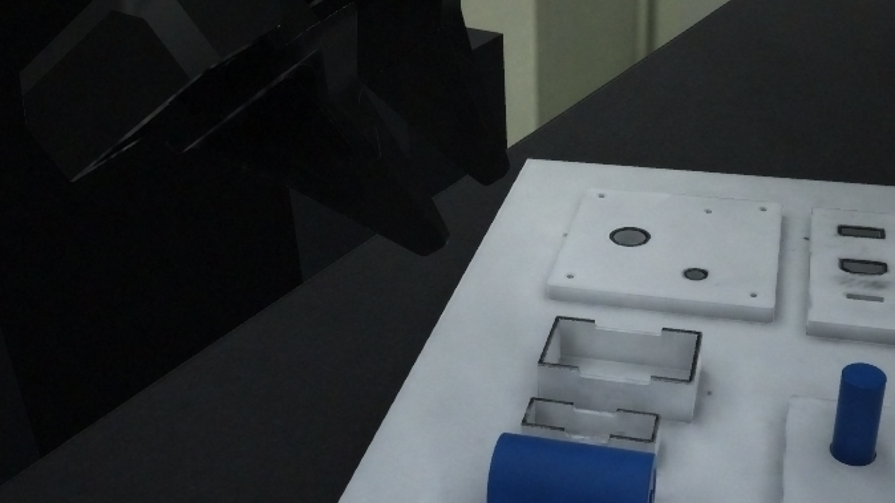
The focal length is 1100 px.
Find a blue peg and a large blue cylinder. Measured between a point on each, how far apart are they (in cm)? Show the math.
Blue peg: at (866, 388), depth ≈ 39.8 cm
Large blue cylinder: at (591, 501), depth ≈ 38.8 cm
Gap across the image ≈ 10.8 cm
Depth gap = 39.8 − 38.8 = 1.0 cm
Distance = √(gap across the image² + depth gap²) = √(10.8² + 1.0²) = 10.8 cm
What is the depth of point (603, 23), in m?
2.148
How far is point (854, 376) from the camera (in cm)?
40.4
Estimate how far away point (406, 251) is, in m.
0.615
